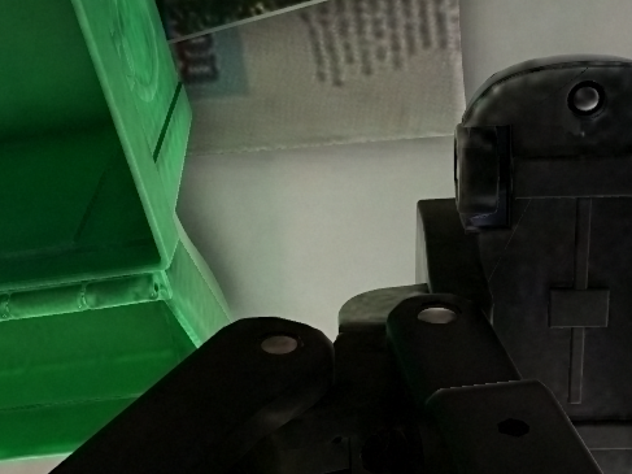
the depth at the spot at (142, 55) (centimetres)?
About 22.7 cm.
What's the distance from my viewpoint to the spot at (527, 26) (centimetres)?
About 25.0 cm.
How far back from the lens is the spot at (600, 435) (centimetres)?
About 15.8 cm.
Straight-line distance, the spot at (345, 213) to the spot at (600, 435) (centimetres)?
About 12.9 cm.
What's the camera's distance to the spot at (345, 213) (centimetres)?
About 27.7 cm.
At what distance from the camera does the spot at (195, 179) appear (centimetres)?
About 27.9 cm.
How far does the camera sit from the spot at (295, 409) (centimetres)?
About 11.3 cm.
